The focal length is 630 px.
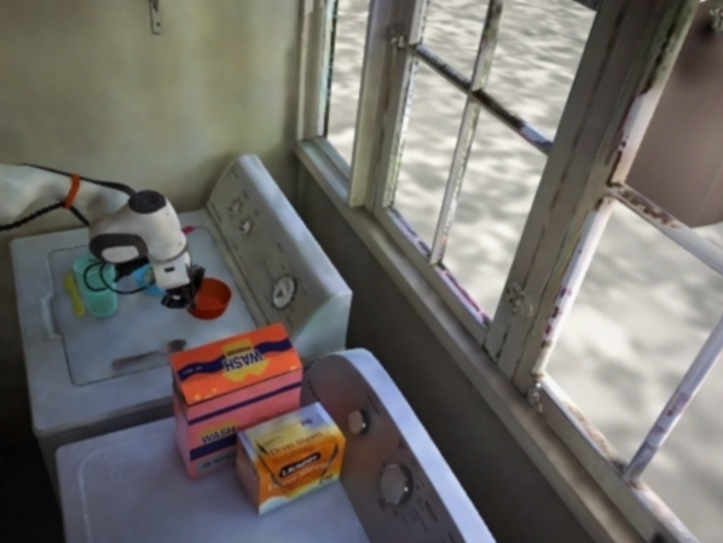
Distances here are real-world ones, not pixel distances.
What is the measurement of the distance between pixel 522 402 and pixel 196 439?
0.631m

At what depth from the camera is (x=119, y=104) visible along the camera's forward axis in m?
1.691

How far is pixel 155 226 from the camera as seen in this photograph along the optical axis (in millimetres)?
1222

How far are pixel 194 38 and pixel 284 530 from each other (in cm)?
124.8

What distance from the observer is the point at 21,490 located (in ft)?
6.964

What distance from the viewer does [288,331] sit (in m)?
1.486

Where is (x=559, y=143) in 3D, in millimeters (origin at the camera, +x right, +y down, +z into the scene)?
(324, -210, 1039)

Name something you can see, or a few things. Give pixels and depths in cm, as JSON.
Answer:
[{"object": "dryer timer dial", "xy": [397, 487], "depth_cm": 112.4}, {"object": "orange detergent box", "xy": [206, 380], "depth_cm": 112.1}]

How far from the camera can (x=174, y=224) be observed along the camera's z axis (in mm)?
1256

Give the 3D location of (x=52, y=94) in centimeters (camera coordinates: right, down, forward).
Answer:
(-78.9, -45.1, 160.2)

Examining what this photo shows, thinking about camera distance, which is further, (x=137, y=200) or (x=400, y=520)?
(x=137, y=200)

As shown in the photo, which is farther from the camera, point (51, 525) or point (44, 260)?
point (51, 525)

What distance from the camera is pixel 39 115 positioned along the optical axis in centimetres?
161.7

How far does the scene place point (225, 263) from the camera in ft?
5.751

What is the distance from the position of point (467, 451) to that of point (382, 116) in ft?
2.688

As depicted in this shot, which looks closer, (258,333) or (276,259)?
(258,333)

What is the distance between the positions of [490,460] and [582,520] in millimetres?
287

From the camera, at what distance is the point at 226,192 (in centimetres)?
184.8
